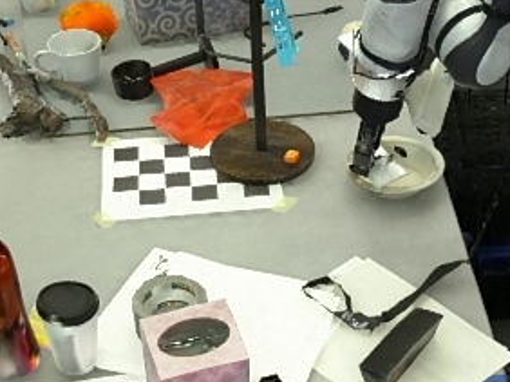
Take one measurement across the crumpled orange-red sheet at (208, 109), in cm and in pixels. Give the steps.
Real span ≈ 13.4 cm
Opposite edges: (164, 107), (245, 111)
Span in pixels = √((245 − 164)² + (111 − 107)²) = 81 px
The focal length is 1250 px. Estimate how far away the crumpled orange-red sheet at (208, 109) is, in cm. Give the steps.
Depth = focal length × real span ÷ span in pixels = 1250 × 13.4 ÷ 81 = 206.8 cm
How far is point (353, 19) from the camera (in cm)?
238.0
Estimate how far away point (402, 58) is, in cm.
172.1
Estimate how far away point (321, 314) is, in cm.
174.3
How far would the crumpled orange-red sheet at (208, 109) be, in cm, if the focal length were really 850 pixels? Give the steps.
Depth = focal length × real span ÷ span in pixels = 850 × 13.4 ÷ 81 = 140.6 cm
